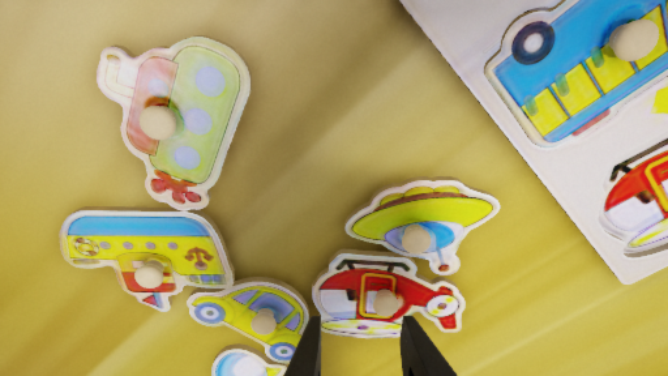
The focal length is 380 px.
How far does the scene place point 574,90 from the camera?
131 millimetres

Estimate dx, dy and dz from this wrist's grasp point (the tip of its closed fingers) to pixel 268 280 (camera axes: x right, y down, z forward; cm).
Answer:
(-4.0, -0.2, 5.7)

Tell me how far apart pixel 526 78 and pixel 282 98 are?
0.279 ft

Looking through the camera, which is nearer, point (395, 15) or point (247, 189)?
point (395, 15)

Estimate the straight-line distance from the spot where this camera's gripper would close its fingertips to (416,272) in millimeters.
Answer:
65

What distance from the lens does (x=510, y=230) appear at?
6.63 inches

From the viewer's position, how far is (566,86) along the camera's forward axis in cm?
13.0

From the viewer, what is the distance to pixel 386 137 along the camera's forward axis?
146mm

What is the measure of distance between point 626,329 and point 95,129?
27.2 cm

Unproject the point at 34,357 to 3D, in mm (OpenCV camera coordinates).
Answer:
(-168, 95, 212)

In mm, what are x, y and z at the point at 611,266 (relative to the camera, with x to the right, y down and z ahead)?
(126, 36, 172)

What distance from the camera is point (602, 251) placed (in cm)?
16.7

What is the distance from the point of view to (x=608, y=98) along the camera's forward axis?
132 mm

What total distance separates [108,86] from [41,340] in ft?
0.524

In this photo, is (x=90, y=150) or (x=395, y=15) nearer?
(x=395, y=15)

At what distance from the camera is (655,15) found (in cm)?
11.9

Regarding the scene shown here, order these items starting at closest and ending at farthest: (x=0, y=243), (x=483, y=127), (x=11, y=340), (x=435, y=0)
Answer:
(x=435, y=0), (x=483, y=127), (x=0, y=243), (x=11, y=340)

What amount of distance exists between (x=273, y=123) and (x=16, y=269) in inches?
5.80

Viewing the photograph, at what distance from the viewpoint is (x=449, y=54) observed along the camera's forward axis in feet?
0.411

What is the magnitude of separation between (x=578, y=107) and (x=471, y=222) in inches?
2.30

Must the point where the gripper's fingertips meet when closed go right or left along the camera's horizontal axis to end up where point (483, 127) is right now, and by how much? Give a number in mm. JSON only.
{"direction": "right", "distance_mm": 48}

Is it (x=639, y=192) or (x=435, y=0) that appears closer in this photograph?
(x=435, y=0)

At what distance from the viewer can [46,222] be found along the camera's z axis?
0.166 m

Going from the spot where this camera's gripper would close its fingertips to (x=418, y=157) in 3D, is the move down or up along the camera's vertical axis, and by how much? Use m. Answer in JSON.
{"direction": "up", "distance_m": 0.058}

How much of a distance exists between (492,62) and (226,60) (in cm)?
8.9

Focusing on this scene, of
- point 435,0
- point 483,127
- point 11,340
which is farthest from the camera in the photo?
point 11,340

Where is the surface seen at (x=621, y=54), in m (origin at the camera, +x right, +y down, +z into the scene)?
(0.089, -0.041, 0.117)
